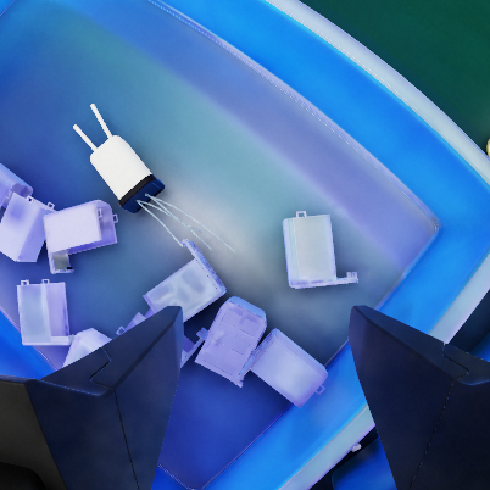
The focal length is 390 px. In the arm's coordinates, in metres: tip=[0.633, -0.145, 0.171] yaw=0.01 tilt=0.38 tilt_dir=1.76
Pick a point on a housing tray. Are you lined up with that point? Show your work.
Housing tray: at (46, 312)
Where the gripper would land: (265, 294)
Gap right in the picture ≈ -0.135 m
Gap up in the picture ≈ -0.012 m
Picture right, in the arm's axes = (cos(yaw), sin(yaw)) = (cos(0.01), sin(0.01)) = (1.000, 0.010)
Picture up, in the arm's axes = (-sin(yaw), cos(yaw)) = (-0.010, 1.000)
Move = gap right × picture right + gap up × picture up = -0.135 × (1.000, 0.010) + (-0.012) × (-0.010, 1.000) = (-0.135, -0.013) m
Goal = tip + move = (0.633, -0.145) + (-0.135, -0.013) = (0.498, -0.158) m
Length of the move = √((-0.135)² + (-0.013)²) = 0.136 m
Lined up (within 0.02 m)? 0.136 ≥ 0.02, so no
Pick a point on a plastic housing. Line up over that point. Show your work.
Plastic housing: at (228, 345)
Where the gripper would land: (265, 294)
Gap right in the picture ≈ -0.019 m
Gap up in the picture ≈ -0.025 m
Picture right, in the arm's axes = (cos(yaw), sin(yaw)) = (cos(0.01), sin(0.01)) = (1.000, 0.010)
Picture up, in the arm's axes = (-sin(yaw), cos(yaw)) = (-0.010, 1.000)
Move = gap right × picture right + gap up × picture up = -0.019 × (1.000, 0.010) + (-0.025) × (-0.010, 1.000) = (-0.019, -0.025) m
Goal = tip + move = (0.633, -0.145) + (-0.019, -0.025) = (0.614, -0.170) m
Length of the move = √((-0.019)² + (-0.025)²) = 0.031 m
Lined up before the move (within 0.02 m)? 0.031 ≥ 0.02, so no
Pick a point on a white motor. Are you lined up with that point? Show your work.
White motor: at (126, 185)
Where the gripper would land: (265, 294)
Gap right in the picture ≈ -0.081 m
Gap up in the picture ≈ 0.065 m
Picture right, in the arm's axes = (cos(yaw), sin(yaw)) = (cos(0.01), sin(0.01)) = (1.000, 0.010)
Picture up, in the arm's axes = (-sin(yaw), cos(yaw)) = (-0.010, 1.000)
Move = gap right × picture right + gap up × picture up = -0.081 × (1.000, 0.010) + 0.065 × (-0.010, 1.000) = (-0.082, 0.064) m
Goal = tip + move = (0.633, -0.145) + (-0.082, 0.064) = (0.551, -0.081) m
Length of the move = √((-0.082)² + 0.064²) = 0.104 m
Lined up (within 0.02 m)? 0.104 ≥ 0.02, so no
